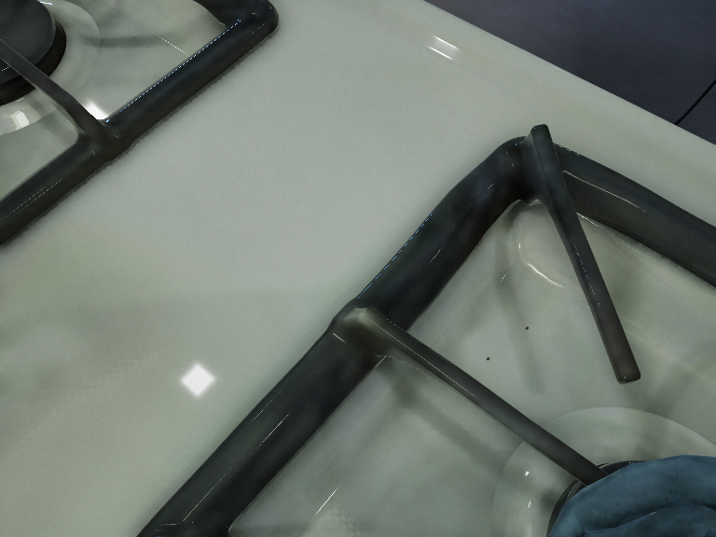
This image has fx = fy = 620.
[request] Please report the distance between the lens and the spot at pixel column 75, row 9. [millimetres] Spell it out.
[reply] three hundred seventy-three millimetres
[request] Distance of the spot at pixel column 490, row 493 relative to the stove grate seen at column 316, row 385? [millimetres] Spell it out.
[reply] seventy-seven millimetres
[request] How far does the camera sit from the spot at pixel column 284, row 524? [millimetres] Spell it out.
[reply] two hundred twenty-four millimetres
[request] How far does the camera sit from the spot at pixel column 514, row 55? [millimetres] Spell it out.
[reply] two hundred ninety-five millimetres
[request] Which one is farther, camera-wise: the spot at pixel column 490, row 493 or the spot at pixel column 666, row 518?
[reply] the spot at pixel column 490, row 493
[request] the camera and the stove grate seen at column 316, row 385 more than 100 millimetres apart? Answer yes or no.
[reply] yes
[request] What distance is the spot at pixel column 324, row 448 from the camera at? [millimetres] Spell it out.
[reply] two hundred twenty-nine millimetres
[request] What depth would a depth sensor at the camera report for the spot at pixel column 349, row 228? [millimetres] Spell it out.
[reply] two hundred sixty millimetres
